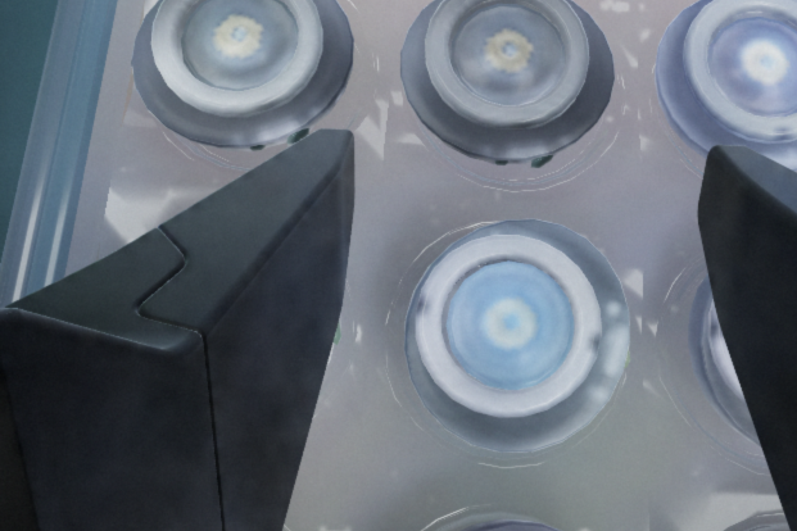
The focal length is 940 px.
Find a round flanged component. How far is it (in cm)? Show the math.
Location: (202, 64)
Edges: (137, 32), (348, 80)
Apparent size = √((348 − 137)² + (80 − 32)²) = 216 px
Real size ≈ 3.9 cm
Depth = focal length × real size ÷ apparent size = 940 × 3.9 ÷ 216 = 17.0 cm
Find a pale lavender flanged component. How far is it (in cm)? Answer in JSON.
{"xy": [728, 87], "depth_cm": 17.2}
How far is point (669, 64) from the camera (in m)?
0.174
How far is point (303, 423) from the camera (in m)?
0.092
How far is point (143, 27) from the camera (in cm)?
17.0
